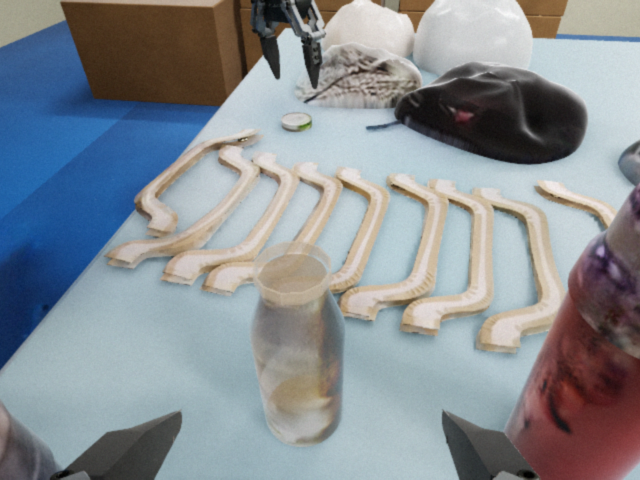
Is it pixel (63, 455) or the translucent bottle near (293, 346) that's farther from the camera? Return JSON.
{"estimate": "pixel (63, 455)"}
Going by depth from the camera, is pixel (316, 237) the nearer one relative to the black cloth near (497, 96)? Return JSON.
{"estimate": true}
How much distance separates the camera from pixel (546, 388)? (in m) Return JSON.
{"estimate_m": 0.255}
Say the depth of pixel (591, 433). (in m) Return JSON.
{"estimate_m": 0.237}
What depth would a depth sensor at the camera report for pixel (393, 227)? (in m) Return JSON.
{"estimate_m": 0.548}
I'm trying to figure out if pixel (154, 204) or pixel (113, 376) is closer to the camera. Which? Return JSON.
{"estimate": "pixel (113, 376)"}
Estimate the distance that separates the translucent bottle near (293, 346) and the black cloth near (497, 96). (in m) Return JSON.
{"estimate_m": 0.590}
